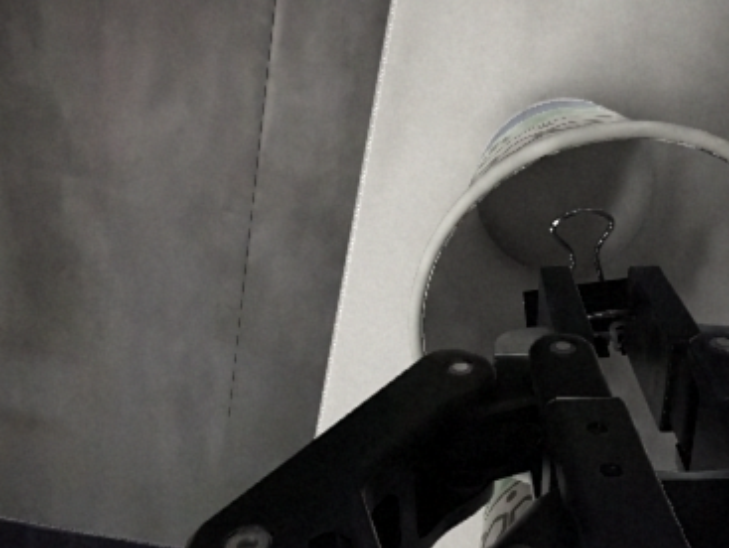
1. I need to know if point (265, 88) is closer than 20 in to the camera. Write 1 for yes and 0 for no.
0
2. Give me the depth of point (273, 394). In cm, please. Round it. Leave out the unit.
133
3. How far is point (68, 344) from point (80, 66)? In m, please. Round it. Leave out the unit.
0.47
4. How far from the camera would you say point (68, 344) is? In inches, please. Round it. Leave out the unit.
53
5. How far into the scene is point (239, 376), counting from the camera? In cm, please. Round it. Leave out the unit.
132
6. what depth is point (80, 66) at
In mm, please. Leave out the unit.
1149
